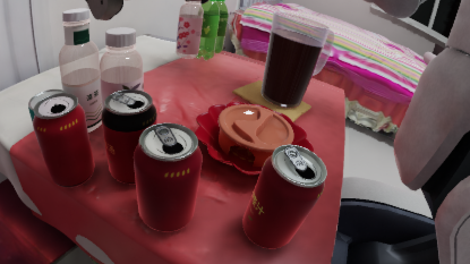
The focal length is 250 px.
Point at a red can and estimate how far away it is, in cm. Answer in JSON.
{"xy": [177, 154], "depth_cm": 22.3}
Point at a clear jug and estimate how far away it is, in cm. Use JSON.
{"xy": [299, 40], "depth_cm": 43.4}
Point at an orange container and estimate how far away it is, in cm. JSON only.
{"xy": [263, 132], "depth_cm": 40.9}
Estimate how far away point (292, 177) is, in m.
0.216
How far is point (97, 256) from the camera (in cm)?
37.3
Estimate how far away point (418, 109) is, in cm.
25.8
